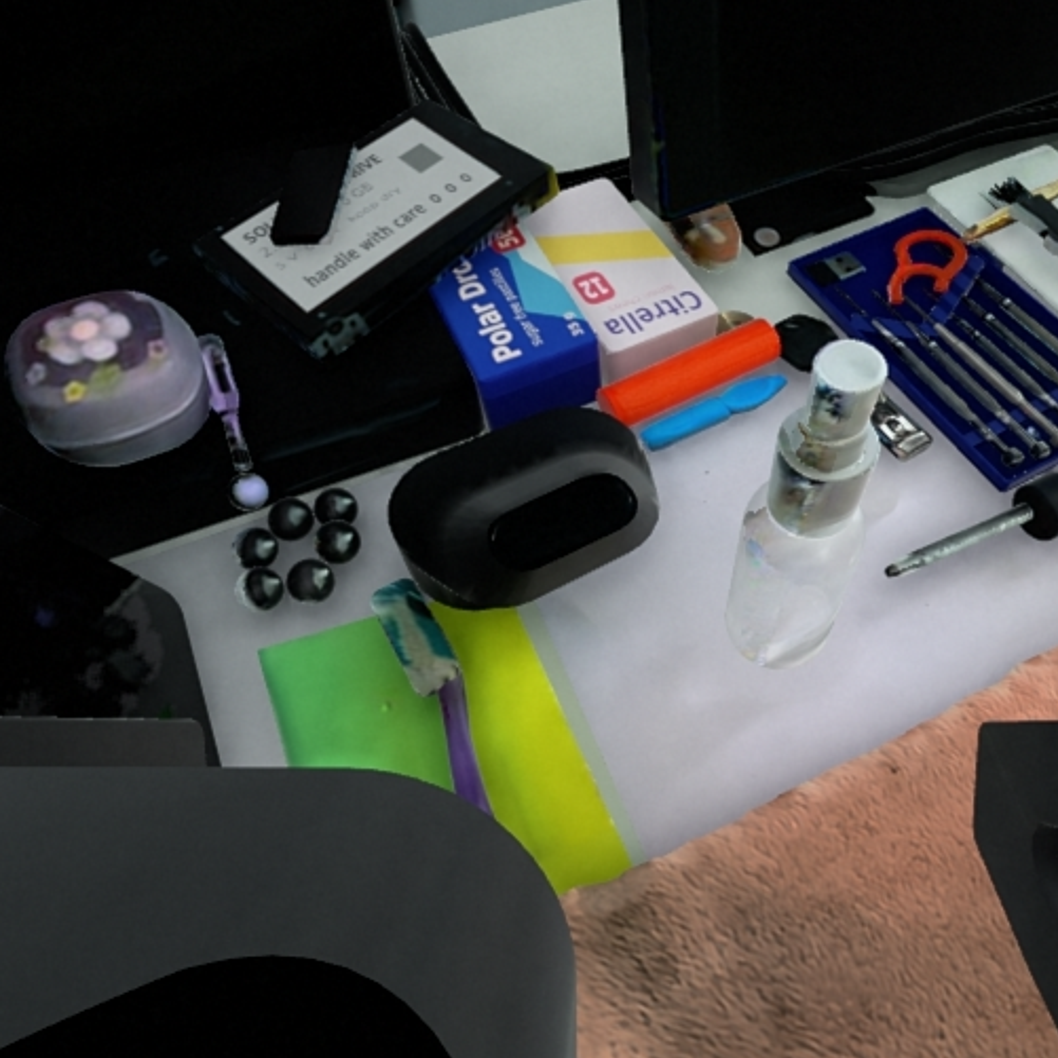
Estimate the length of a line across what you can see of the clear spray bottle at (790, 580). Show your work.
True size ≈ 2.9 cm
Endpoints: (732, 566), (844, 594)
Size in pixels = √((844 − 732)² + (594 − 566)²) = 115 px
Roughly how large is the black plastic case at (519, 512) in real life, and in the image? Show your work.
True size ≈ 7.5 cm
Endpoints: (403, 559), (648, 461)
Size in pixels = √((648 − 403)² + (559 − 461)²) = 264 px
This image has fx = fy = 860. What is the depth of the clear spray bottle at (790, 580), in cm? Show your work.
Depth = focal length × true size / size in pixels = 860 × 2.9 / 115 = 21.7 cm
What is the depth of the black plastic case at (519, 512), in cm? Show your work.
Depth = focal length × true size / size in pixels = 860 × 7.5 / 264 = 24.4 cm
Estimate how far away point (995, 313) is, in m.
0.320
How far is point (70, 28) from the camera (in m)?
0.286
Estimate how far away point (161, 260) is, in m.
0.301
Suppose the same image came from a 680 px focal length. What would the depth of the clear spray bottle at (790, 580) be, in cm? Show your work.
Depth = focal length × true size / size in pixels = 680 × 2.9 / 115 = 17.1 cm
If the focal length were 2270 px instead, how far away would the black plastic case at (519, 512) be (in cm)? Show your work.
Depth = focal length × true size / size in pixels = 2270 × 7.5 / 264 = 64.5 cm
